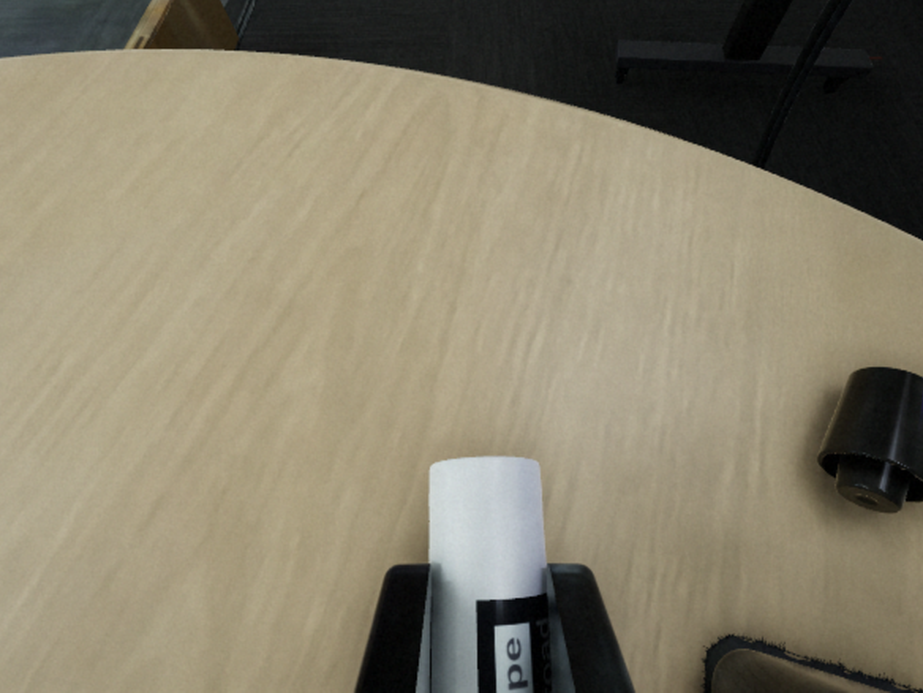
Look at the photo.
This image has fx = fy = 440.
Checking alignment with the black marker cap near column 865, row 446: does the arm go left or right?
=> right
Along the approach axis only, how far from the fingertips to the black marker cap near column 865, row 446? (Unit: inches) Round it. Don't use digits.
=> one inch
